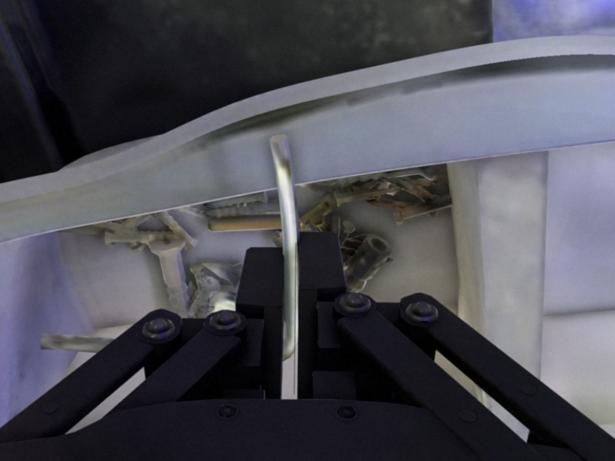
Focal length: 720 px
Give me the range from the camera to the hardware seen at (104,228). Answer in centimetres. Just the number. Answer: 22.2
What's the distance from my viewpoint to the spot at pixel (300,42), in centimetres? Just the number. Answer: 20.3
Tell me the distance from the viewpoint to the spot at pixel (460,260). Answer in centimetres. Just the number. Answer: 21.8
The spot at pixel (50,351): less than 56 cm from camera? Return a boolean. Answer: true
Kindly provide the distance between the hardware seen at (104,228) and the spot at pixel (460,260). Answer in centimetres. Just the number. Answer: 10.9
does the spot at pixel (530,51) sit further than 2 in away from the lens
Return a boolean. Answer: true
